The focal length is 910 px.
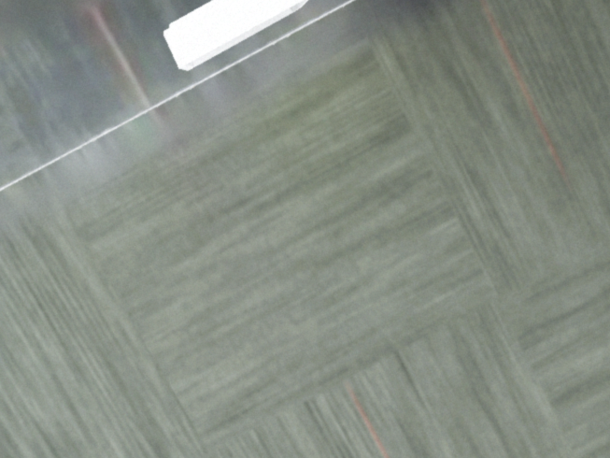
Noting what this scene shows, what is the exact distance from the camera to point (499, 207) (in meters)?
1.687

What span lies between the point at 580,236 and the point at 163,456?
883mm

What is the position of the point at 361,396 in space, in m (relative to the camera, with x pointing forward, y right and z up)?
(1.718, 0.107, -0.316)

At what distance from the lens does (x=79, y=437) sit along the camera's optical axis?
167.9cm

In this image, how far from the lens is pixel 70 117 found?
159.1 cm

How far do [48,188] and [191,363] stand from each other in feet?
1.336

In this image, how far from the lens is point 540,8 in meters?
1.639

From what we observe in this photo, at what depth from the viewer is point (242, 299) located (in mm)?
1668

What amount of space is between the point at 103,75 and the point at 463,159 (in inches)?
25.97

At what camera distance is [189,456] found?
1704mm

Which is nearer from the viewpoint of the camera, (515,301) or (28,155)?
(28,155)

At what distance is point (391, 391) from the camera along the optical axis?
1722 millimetres

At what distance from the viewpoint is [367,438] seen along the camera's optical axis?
5.682 feet

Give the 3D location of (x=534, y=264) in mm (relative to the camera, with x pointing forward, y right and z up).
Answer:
(1710, 431, -67)

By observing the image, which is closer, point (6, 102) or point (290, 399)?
point (6, 102)

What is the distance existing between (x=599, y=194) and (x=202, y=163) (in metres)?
0.737

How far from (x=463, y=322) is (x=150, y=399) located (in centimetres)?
60.0

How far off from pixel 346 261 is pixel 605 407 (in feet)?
1.940

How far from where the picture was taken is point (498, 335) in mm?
1725

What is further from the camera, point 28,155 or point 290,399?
point 290,399

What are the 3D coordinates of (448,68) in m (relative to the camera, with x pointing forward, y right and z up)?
(1.640, 0.258, 0.287)
